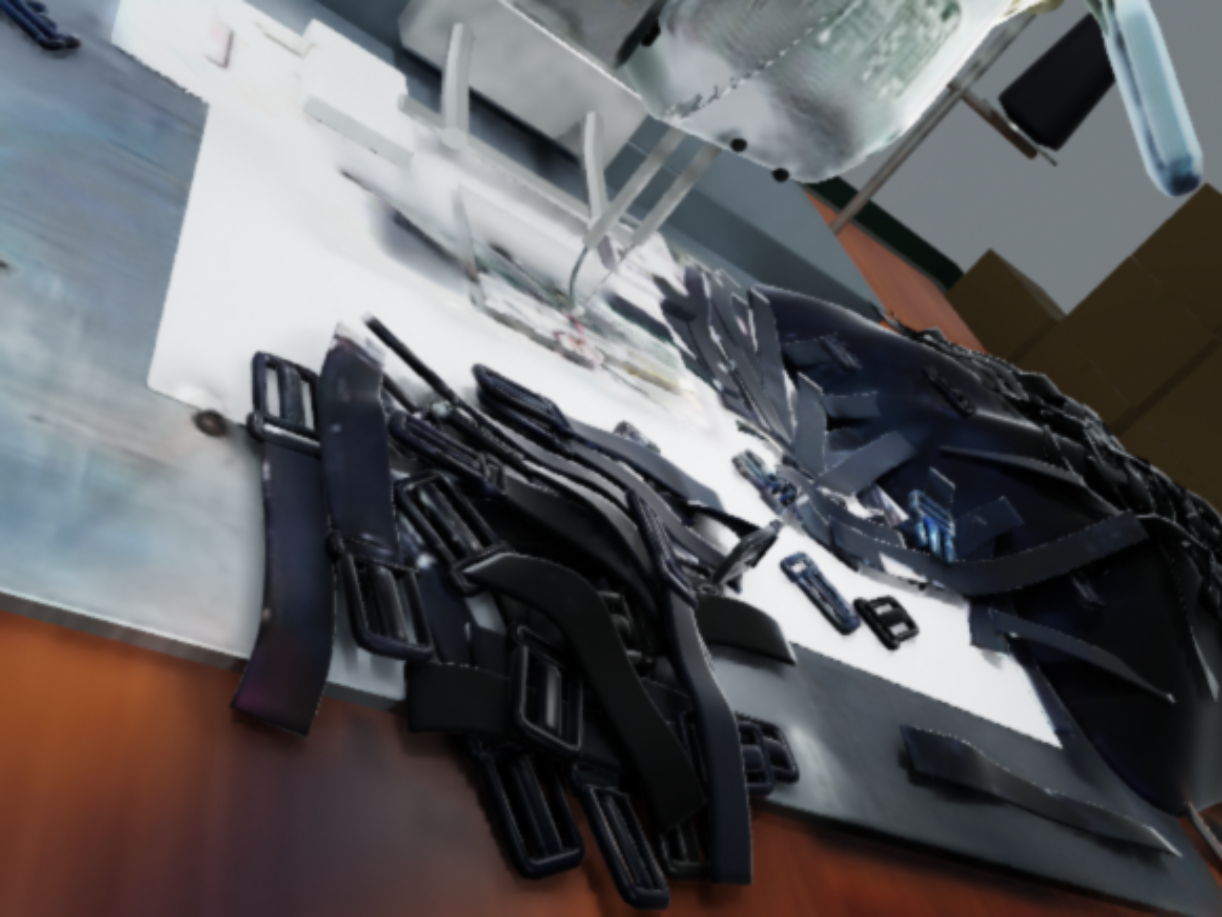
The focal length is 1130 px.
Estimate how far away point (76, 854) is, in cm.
21.7
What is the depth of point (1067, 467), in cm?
69.2
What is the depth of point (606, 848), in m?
0.294
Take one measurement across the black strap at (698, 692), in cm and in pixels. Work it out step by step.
Actual span: about 12.7 cm
Edge pixels: (659, 517), (742, 884)
Span in the image = sqrt((742 - 659)^2 + (884 - 517)^2) = 376 px
